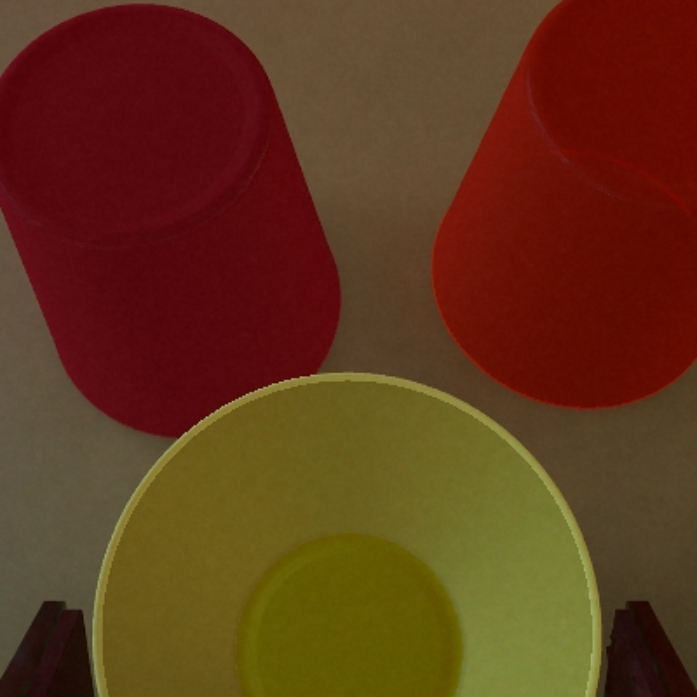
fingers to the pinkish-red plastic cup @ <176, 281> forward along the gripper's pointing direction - 4.1 cm
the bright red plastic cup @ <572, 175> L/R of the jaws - Right
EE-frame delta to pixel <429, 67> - Right by 2.4 cm, up by 7.7 cm, forward by 16.4 cm
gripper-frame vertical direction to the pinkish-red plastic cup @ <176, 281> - Up
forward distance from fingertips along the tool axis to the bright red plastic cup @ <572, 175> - 4.5 cm
